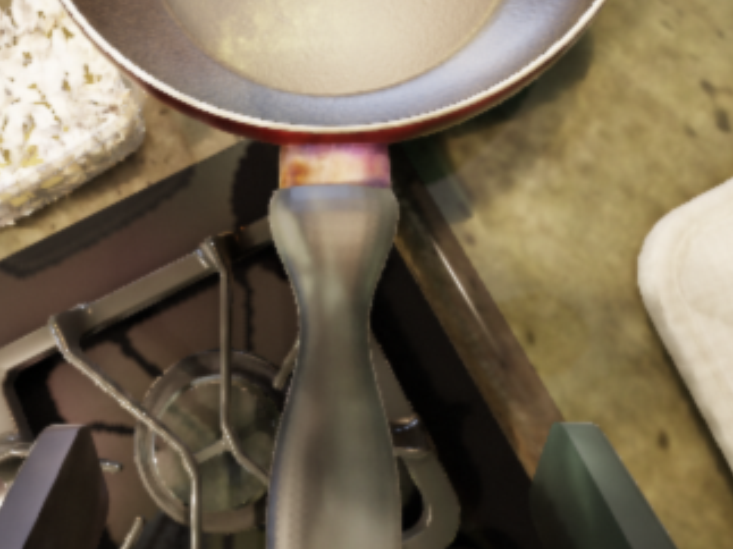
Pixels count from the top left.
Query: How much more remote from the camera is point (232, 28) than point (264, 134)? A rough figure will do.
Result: Just about 4 centimeters.
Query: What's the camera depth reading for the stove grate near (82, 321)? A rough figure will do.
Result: Depth: 31 centimeters.
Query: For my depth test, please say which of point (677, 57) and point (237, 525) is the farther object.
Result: That's point (237, 525).
